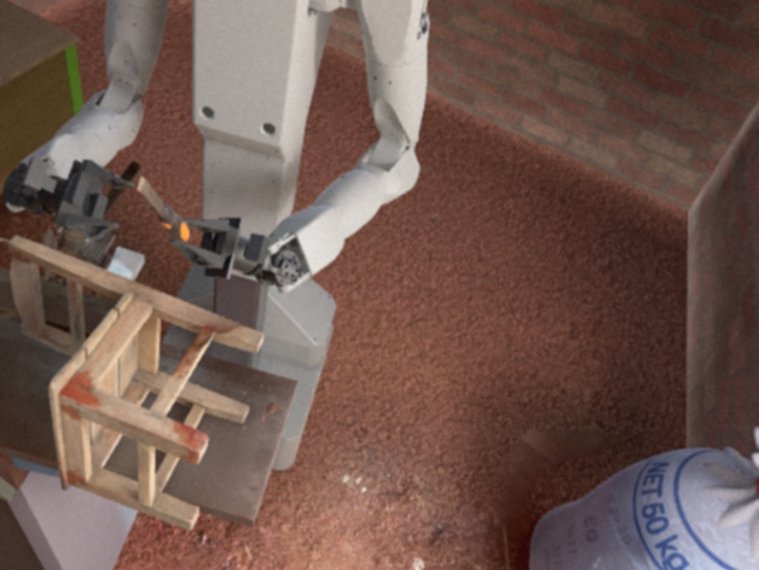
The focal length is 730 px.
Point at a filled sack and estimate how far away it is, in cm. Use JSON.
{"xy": [694, 543], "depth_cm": 161.0}
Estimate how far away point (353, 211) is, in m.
1.386
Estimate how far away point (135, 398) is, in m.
1.434
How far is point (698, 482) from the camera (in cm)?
167.7
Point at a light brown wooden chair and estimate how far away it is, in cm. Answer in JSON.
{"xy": [87, 418], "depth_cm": 114.1}
